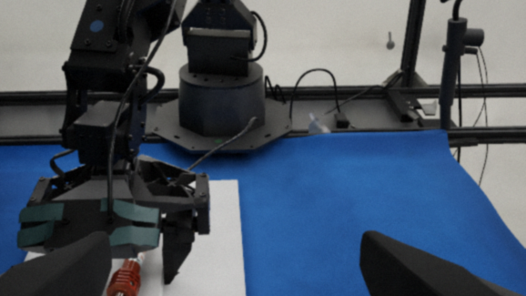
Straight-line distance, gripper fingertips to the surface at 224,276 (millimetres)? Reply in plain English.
Approximately 401 mm.
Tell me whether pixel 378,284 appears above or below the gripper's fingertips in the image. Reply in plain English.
Pixel 378,284 appears below the gripper's fingertips in the image.
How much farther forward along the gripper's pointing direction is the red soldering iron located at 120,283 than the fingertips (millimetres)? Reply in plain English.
Around 233 mm forward.
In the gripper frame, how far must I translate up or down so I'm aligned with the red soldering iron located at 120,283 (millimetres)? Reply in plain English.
235 mm down in the tool frame.
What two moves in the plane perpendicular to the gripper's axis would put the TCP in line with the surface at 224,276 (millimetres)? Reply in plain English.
You'd move 10 mm left and 278 mm down.
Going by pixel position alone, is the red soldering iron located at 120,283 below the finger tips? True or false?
True.
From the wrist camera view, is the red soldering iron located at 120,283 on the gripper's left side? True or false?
true
